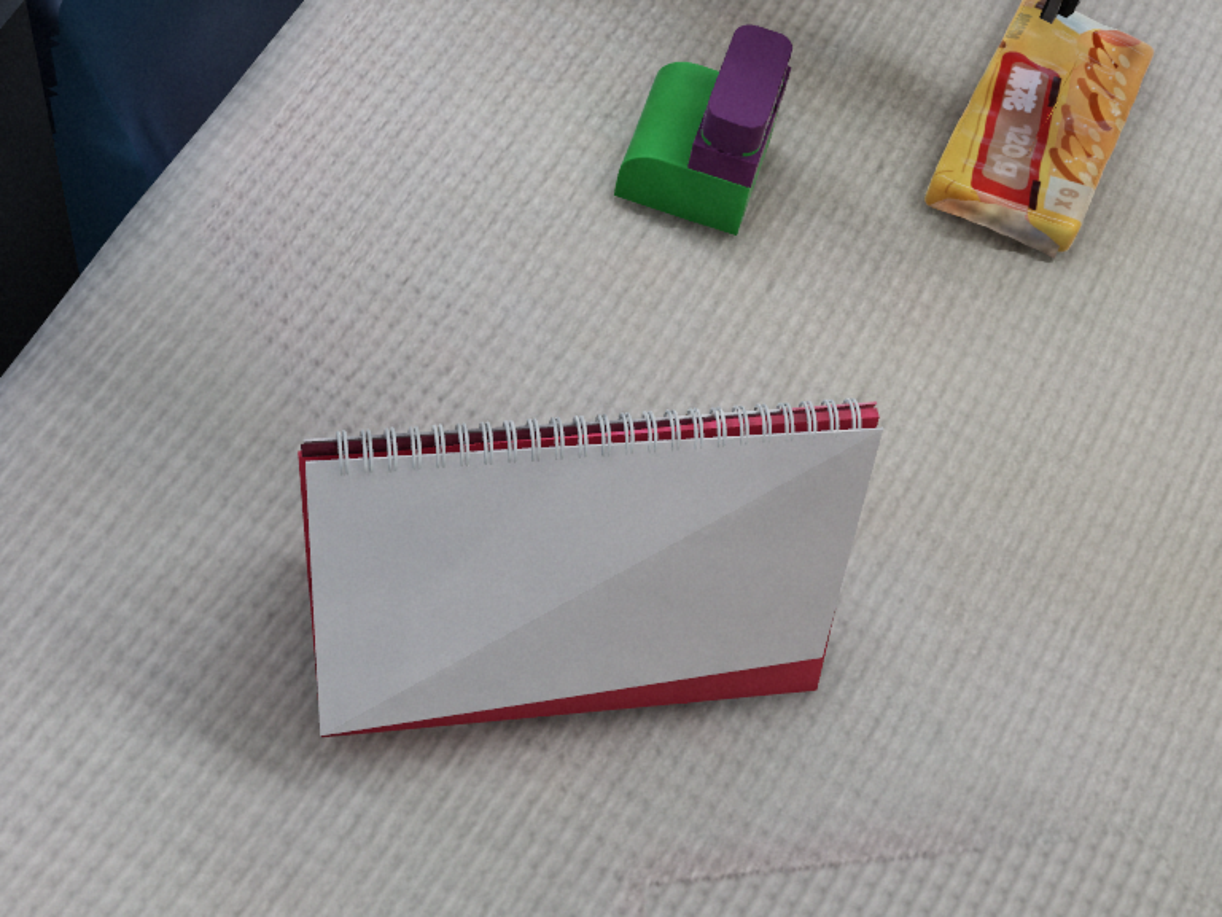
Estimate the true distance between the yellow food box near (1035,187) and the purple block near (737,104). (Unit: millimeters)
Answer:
166 mm.
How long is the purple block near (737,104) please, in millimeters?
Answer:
72 mm.
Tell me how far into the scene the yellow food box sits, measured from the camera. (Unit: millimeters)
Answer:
996 mm.
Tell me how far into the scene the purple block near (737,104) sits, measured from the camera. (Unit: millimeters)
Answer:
929 mm.
